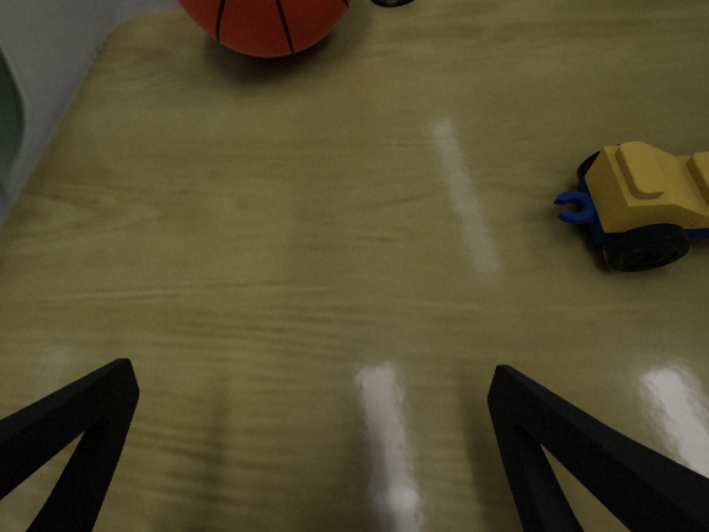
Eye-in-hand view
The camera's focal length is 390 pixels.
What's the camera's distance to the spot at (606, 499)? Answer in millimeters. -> Approximately 69 mm.
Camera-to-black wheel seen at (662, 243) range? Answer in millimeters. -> About 160 mm.
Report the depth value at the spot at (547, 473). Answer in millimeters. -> The camera is 94 mm from the spot at (547, 473).
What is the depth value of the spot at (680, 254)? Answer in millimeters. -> That's 168 mm.
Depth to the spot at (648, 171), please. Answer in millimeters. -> I'd estimate 157 mm.
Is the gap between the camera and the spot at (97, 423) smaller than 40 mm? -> no
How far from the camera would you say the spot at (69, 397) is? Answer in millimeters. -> It's about 76 mm away.
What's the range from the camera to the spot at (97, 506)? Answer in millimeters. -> The spot at (97, 506) sits about 86 mm away.
